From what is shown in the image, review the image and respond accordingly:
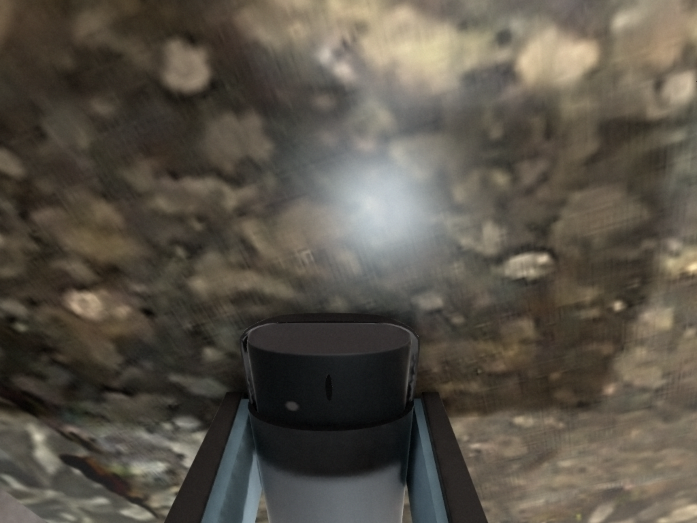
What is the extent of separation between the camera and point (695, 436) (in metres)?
0.104

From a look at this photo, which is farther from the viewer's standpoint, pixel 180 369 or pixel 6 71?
pixel 180 369

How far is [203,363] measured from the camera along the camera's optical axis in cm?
9.0

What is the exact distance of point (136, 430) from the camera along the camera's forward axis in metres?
0.101

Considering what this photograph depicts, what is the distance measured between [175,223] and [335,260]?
0.032 metres

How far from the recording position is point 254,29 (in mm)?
59

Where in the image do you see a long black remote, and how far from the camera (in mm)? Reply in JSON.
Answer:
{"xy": [316, 387], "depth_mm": 77}

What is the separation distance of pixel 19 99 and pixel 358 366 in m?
0.075

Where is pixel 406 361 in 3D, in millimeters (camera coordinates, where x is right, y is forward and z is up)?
(12, 78, -21)

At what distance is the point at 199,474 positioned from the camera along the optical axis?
2.91 inches

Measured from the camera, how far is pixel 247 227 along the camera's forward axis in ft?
0.243

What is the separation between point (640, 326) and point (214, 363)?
0.100m

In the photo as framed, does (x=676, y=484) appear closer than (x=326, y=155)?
No

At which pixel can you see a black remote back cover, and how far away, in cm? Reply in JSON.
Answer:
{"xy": [361, 479], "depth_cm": 8.9}

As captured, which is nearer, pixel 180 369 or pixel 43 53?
pixel 43 53

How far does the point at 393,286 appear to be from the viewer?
81mm

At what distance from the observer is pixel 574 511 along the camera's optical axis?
12.1cm

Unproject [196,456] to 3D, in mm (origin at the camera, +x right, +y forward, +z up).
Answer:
(-31, 78, -40)

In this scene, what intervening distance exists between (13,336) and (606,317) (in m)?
0.135
